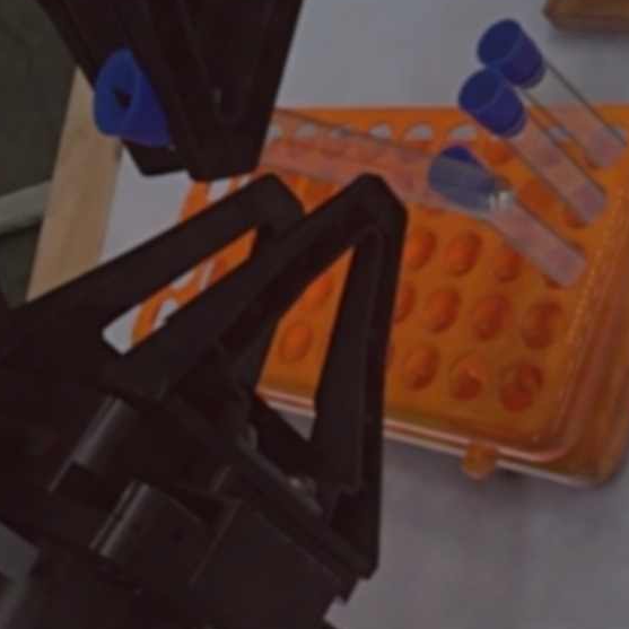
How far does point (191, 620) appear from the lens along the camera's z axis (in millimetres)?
205

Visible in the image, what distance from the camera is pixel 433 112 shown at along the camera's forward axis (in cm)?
47.0

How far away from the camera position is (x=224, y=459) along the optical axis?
0.696 ft

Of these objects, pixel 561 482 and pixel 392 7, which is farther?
pixel 392 7

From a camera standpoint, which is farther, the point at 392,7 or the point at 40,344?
the point at 392,7

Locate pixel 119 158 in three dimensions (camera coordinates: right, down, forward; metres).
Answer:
(-0.119, -0.095, 0.737)

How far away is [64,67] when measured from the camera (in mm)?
2139

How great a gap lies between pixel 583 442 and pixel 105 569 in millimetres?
233

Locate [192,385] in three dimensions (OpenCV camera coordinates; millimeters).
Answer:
(-23, 14, 228)

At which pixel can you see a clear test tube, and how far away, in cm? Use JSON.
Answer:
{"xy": [288, 150], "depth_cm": 24.5}

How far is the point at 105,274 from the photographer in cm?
26.2

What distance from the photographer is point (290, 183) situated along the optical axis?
52.9cm

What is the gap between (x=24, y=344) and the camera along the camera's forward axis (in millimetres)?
250

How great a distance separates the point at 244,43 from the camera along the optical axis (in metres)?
0.231

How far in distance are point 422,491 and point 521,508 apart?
0.046 metres

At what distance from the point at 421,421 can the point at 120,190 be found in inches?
13.10

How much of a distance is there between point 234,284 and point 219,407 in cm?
2.5
